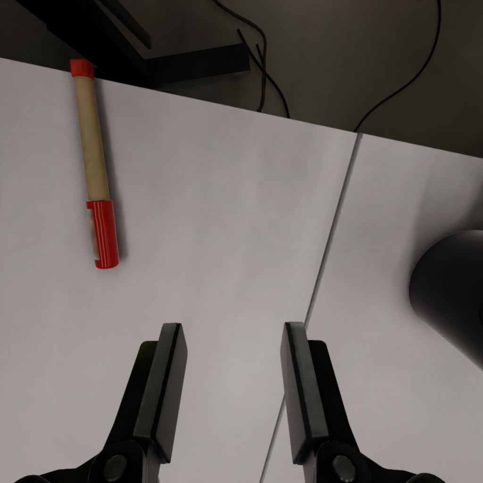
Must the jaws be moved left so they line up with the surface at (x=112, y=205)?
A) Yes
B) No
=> A
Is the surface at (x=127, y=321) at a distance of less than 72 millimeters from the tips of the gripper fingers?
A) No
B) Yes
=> A
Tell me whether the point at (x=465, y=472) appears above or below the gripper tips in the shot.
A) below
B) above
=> A
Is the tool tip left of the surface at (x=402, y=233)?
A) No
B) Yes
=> B
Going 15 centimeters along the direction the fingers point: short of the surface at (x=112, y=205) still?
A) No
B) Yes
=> A
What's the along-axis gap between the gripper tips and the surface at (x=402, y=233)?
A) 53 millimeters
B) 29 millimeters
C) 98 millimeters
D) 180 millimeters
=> C
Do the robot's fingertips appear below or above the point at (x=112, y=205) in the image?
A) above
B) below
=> B
